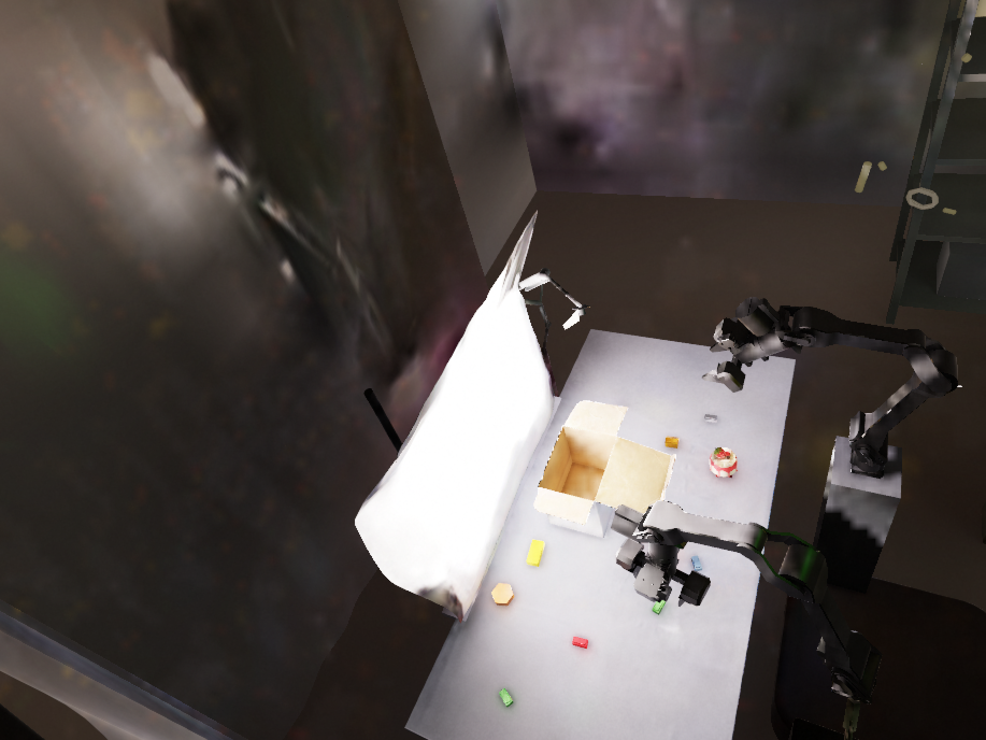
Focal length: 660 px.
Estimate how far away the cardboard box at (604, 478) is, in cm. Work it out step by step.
Real size: about 32.0 cm
Edge pixels: (588, 533), (626, 406)
Size in pixels = sqrt((626 - 588)^2 + (533 - 406)^2) = 133 px
Depth = focal length * real size / size in pixels = 660 * 32.0 / 133 = 158.8 cm
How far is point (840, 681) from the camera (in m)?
1.174
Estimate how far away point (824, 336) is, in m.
1.290
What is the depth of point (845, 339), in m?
1.290
